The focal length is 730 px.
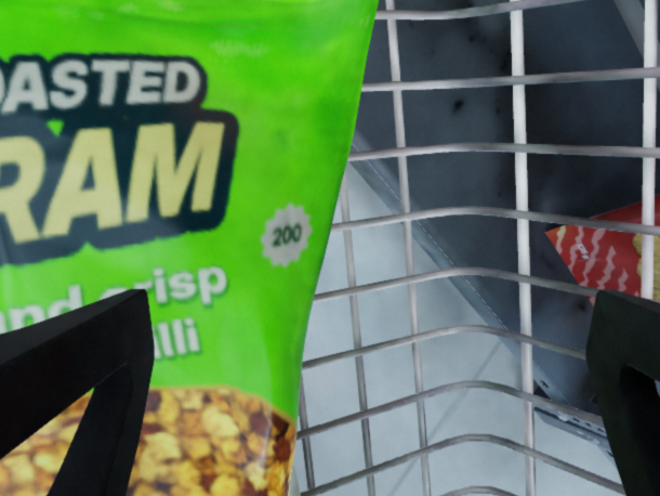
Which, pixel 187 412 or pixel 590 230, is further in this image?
pixel 590 230

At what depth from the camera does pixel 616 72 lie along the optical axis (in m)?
0.209

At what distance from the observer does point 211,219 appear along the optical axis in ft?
0.613

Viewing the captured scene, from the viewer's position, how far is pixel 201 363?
18.7cm

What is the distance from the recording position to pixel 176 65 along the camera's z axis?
190mm

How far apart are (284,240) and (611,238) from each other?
2.390 feet

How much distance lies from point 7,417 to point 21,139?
0.356ft

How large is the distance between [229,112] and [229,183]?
0.068 feet

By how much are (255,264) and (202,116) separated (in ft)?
0.133

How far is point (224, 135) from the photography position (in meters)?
0.191

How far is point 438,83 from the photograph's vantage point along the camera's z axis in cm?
25.0

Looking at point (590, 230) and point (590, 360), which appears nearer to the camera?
point (590, 360)

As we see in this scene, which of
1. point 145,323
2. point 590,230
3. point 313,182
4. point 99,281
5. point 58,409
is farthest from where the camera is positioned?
point 590,230

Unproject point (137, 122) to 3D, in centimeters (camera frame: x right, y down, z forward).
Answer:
(-4.7, -3.0, 17.9)

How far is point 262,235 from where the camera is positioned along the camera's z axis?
0.192 metres

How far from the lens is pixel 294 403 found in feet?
0.650

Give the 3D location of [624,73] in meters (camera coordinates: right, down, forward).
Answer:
(0.083, -0.049, 0.206)
